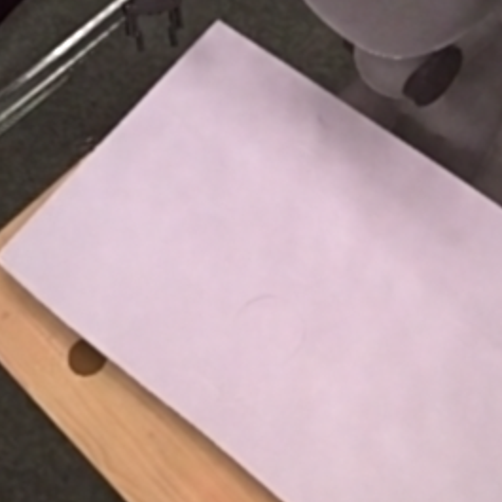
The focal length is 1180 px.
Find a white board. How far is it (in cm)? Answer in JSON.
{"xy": [281, 266], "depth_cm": 163.6}
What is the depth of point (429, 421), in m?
1.53
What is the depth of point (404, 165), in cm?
168.8
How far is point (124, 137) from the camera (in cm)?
174.3
